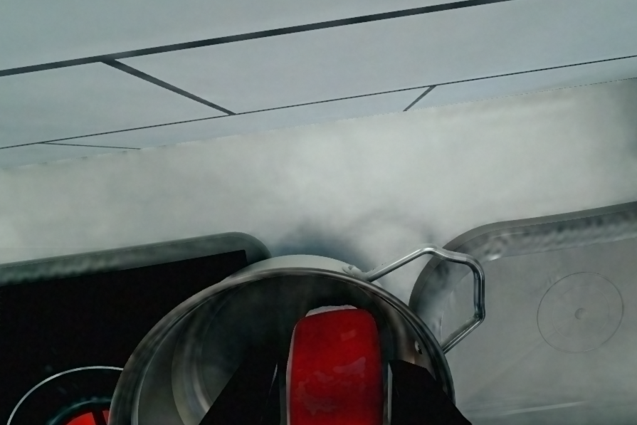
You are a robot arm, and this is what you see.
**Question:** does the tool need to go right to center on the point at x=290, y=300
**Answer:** nope

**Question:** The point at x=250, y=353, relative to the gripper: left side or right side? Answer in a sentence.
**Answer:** To center on the point at x=250, y=353, the arm must translate left.

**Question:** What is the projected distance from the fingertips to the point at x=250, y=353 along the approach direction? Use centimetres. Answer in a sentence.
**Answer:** The fingertips would come level with the point at x=250, y=353 after a forward move of 0.9 cm.

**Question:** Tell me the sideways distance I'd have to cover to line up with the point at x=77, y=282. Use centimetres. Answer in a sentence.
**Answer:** Lining my fingers up with the point at x=77, y=282 takes a sideways move of 10.0 cm left.

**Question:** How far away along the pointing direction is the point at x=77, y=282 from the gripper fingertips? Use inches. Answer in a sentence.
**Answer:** The approach-axis offset between the TCP and the point at x=77, y=282 is 0.5 in.

